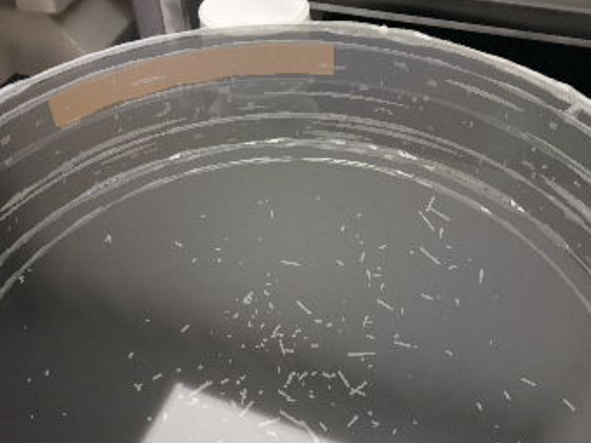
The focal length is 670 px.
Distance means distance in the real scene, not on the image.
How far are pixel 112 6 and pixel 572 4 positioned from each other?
205 mm

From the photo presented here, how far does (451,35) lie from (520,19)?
1.044ft

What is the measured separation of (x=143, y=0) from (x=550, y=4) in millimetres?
158

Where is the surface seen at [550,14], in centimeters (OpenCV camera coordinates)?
(8.7, -7.0, 22.7)

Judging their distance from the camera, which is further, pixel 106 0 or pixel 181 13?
pixel 106 0

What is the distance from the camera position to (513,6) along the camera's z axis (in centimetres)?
22.9

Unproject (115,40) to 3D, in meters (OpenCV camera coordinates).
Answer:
(-0.083, -0.084, 0.316)

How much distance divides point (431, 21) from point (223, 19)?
0.081 m

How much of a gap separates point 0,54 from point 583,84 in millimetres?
384

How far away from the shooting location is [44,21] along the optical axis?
295 millimetres

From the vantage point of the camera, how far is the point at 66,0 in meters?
0.293

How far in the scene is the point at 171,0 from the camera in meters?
0.274

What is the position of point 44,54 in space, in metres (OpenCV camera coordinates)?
(-0.113, -0.075, 0.308)

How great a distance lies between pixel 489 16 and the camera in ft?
0.767

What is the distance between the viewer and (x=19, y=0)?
0.948 ft

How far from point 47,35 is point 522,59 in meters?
0.353

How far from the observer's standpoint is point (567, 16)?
225 millimetres

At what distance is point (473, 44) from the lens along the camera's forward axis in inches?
20.70

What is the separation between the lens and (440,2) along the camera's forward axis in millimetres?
236
